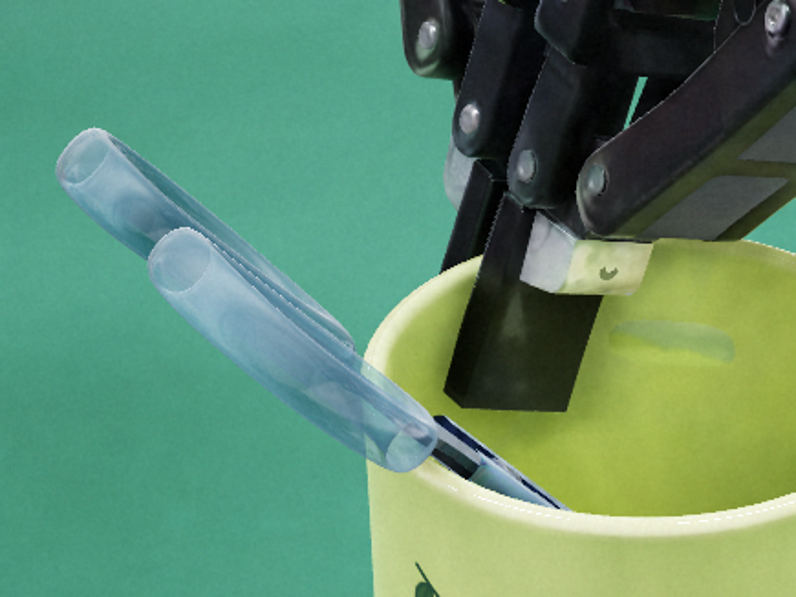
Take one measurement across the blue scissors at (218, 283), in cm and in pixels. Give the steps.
Actual span ≈ 6.4 cm
Edges: (64, 151), (424, 460)
Span in pixels = √((424 − 64)² + (460 − 151)²) = 474 px
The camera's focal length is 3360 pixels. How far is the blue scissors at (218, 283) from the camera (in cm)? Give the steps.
Distance = focal length × actual span ÷ span in pixels = 3360 × 6.4 ÷ 474 = 45.4 cm
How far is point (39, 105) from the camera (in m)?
0.857
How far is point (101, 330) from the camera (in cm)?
76.6
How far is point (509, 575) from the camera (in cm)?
48.5
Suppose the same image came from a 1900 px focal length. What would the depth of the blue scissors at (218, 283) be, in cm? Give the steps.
Distance = focal length × actual span ÷ span in pixels = 1900 × 6.4 ÷ 474 = 25.7 cm
